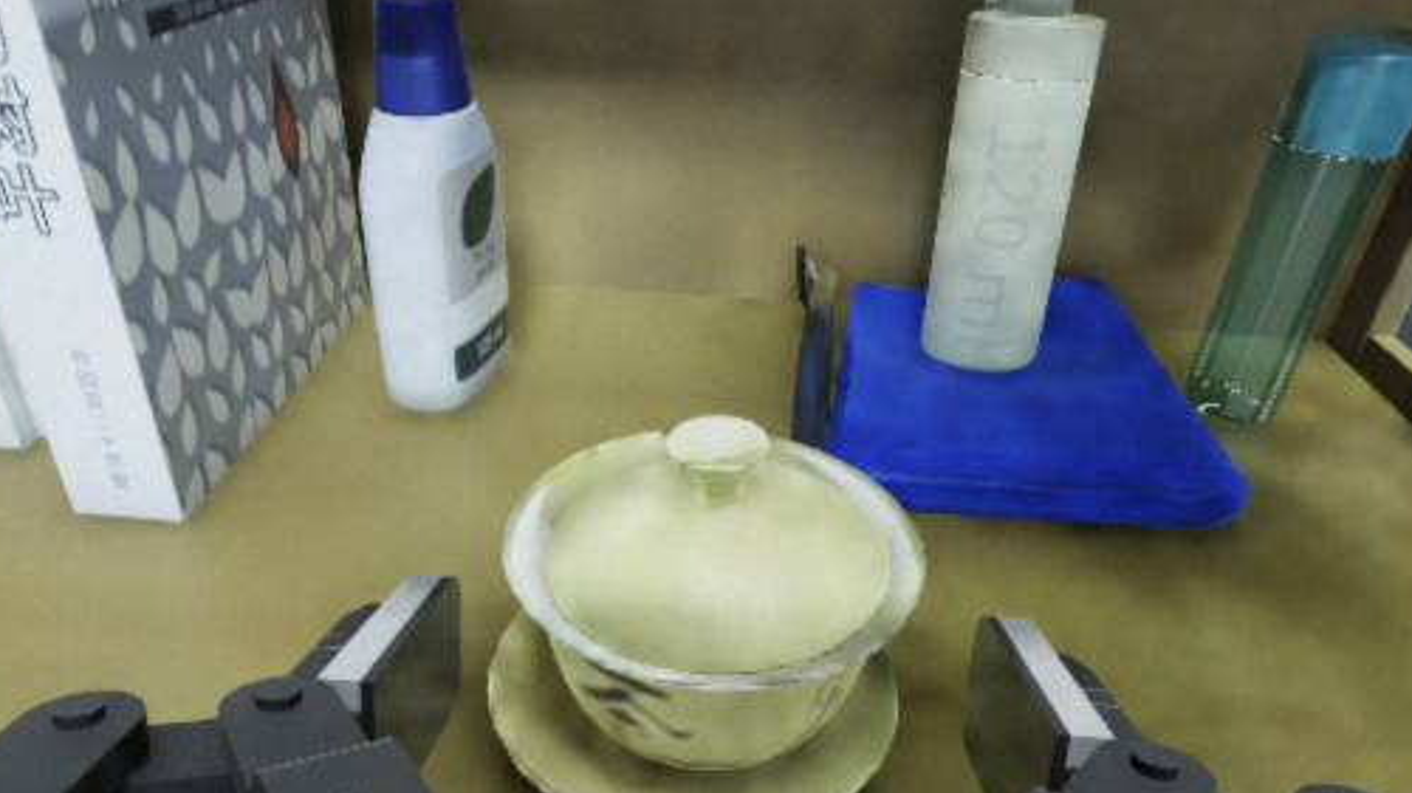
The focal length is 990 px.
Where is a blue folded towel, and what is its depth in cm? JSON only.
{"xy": [1026, 438], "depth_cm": 32.4}
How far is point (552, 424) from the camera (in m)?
0.365
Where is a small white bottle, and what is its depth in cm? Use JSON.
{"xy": [458, 263], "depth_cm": 34.0}
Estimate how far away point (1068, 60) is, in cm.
33.3
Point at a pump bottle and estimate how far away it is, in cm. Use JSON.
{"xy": [998, 266], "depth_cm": 36.8}
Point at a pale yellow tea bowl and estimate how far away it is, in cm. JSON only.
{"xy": [704, 735], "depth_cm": 19.6}
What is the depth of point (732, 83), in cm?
41.5
